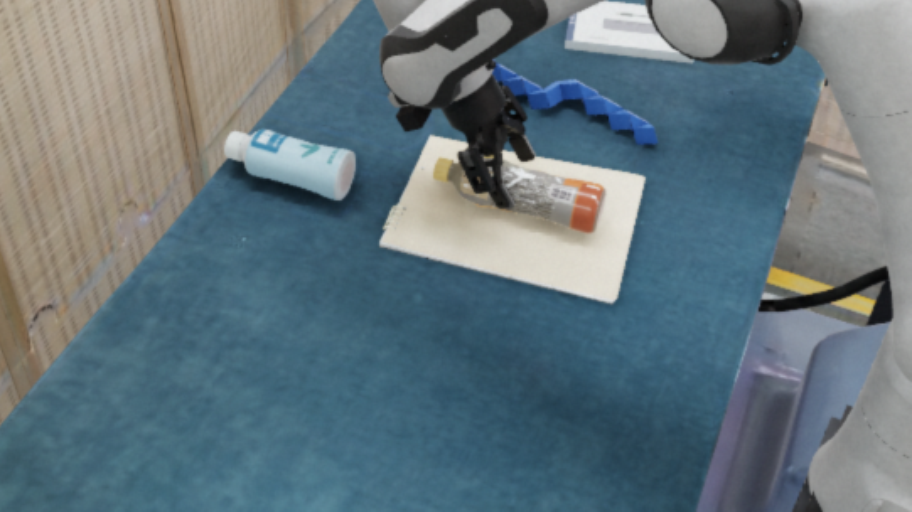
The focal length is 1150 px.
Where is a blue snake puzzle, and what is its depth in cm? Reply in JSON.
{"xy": [590, 103], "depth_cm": 158.8}
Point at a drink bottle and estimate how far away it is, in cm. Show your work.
Position in the image: (528, 191)
Opposite edges: (544, 218), (555, 175)
Span in the image = √((555 − 544)² + (218 − 175)²) = 44 px
Physical span ≈ 5.6 cm
Depth = focal length × physical span / span in the image = 1150 × 5.6 / 44 = 146.4 cm
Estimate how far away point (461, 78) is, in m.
1.156
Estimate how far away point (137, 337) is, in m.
1.328
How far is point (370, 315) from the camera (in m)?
1.346
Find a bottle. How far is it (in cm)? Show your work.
Position in the image: (262, 147)
Opposite edges: (241, 144), (353, 178)
Span in the image = √((353 − 241)² + (178 − 144)²) = 117 px
Physical span ≈ 15.4 cm
Depth = focal length × physical span / span in the image = 1150 × 15.4 / 117 = 151.4 cm
